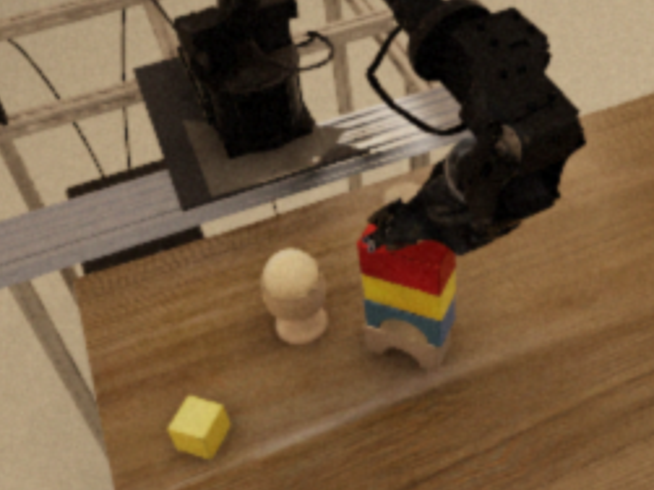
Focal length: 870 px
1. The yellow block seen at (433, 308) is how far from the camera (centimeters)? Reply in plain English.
From the lens, the yellow block seen at (433, 308) is about 61.0 centimeters away.
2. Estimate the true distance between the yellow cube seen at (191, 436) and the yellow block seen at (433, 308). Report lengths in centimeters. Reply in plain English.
The yellow block seen at (433, 308) lies at a distance from the yellow cube seen at (191, 436) of about 19.1 centimeters.
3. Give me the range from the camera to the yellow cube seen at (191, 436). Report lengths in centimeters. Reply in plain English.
In camera coordinates, the yellow cube seen at (191, 436) has a depth of 61.4 centimeters.
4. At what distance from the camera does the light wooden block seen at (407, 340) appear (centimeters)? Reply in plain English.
The distance from the camera to the light wooden block seen at (407, 340) is 64.8 centimeters.
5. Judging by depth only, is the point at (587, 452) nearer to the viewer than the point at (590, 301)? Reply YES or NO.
YES
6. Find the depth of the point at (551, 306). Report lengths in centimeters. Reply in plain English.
The range from the camera to the point at (551, 306) is 68.9 centimeters.
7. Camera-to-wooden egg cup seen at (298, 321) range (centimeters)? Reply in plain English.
From where the picture was taken, the wooden egg cup seen at (298, 321) is about 69.1 centimeters away.
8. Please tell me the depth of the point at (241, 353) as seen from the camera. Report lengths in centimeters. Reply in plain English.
The distance between the lens and the point at (241, 353) is 69.5 centimeters.
